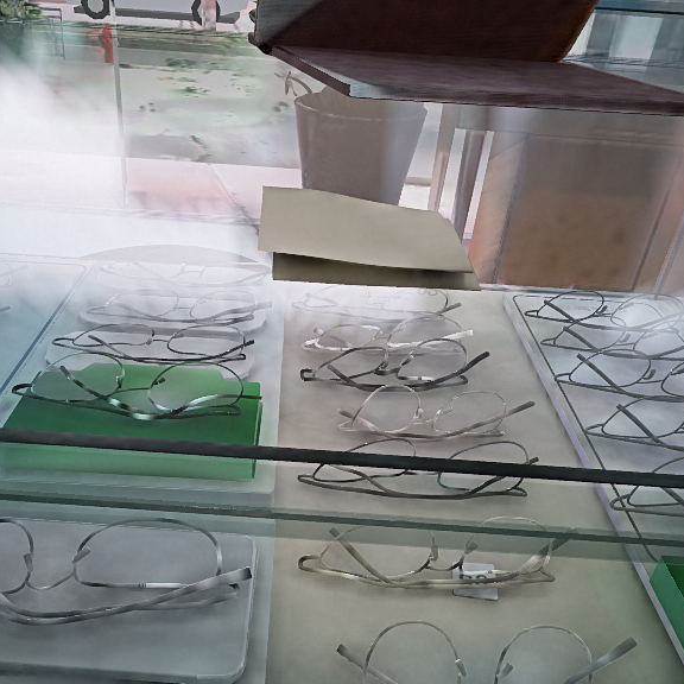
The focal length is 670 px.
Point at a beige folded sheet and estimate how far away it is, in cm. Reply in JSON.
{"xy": [323, 247], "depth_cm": 16.8}
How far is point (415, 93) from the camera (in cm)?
35.8
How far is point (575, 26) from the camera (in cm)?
43.9
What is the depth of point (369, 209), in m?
0.189
